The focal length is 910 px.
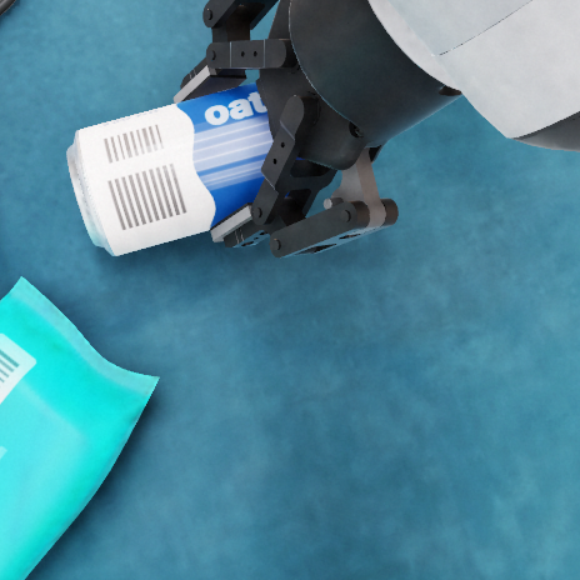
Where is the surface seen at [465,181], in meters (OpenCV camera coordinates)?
(0.098, -0.061, 0.512)

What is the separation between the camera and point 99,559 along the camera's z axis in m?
0.456

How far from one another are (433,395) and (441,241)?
8.4 centimetres

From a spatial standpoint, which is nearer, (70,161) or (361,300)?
(70,161)

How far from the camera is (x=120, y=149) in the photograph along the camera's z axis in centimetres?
42.1

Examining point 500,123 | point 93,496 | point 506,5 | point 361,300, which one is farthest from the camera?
point 361,300

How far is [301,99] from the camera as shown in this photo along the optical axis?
37.4 centimetres

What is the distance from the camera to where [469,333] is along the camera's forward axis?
0.496 m

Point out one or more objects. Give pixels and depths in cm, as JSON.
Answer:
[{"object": "teal wet wipes pack", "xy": [51, 394], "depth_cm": 43.1}]

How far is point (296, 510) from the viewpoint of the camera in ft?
1.542

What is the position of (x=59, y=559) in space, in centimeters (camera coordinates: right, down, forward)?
(-11.5, 13.4, 45.4)

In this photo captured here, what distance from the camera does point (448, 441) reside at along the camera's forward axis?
48.4 centimetres

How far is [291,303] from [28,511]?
17.0cm

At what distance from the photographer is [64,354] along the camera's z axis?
0.449 m

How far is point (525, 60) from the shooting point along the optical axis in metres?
0.187

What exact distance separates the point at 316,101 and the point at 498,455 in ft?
0.722

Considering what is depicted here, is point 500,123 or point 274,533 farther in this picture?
point 274,533

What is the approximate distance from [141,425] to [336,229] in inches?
6.44
